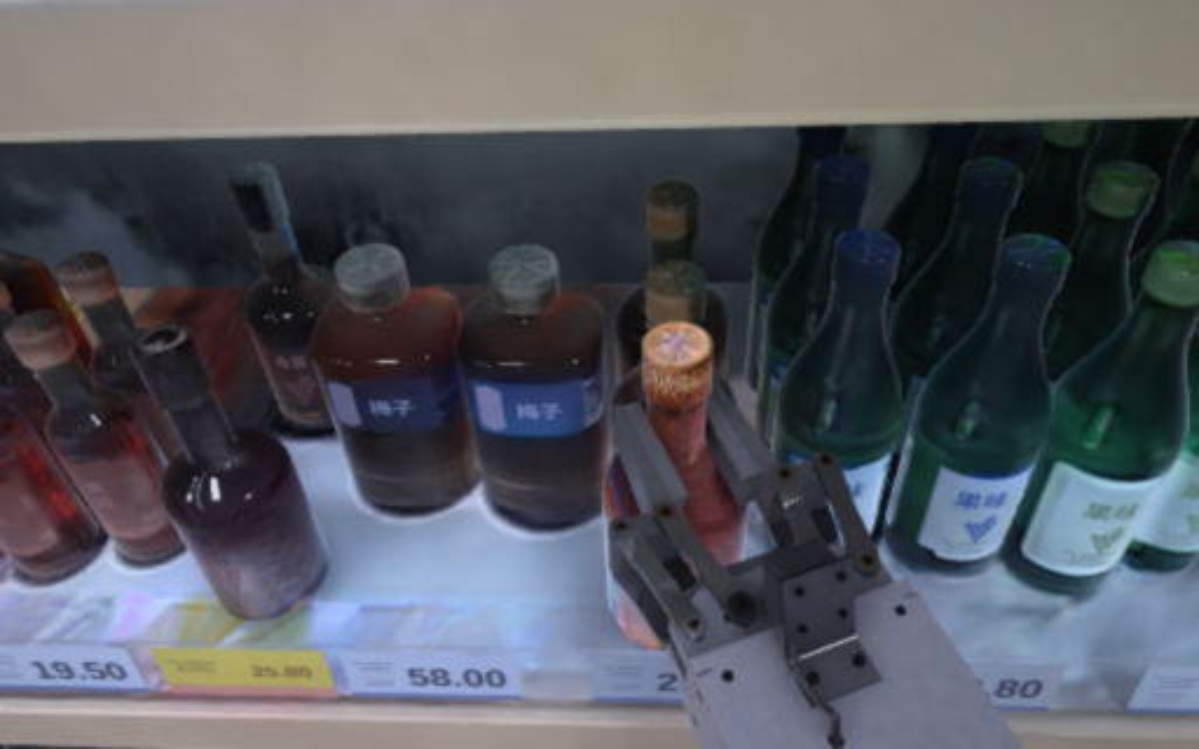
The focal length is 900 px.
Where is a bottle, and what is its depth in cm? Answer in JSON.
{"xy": [542, 443], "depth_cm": 52.6}
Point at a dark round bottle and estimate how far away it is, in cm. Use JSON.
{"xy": [214, 509], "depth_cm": 45.6}
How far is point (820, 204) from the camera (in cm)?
46.4
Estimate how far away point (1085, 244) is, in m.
0.460
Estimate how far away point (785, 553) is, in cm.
31.2
